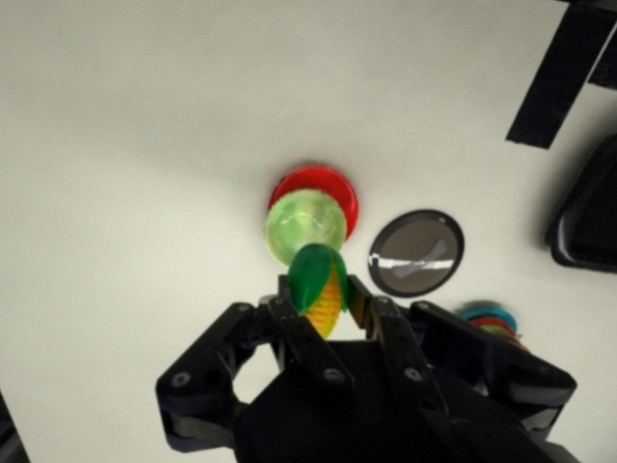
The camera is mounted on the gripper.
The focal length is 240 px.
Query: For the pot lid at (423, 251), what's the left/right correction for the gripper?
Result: That's 145 millimetres right.
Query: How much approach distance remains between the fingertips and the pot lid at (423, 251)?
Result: Approximately 105 millimetres.
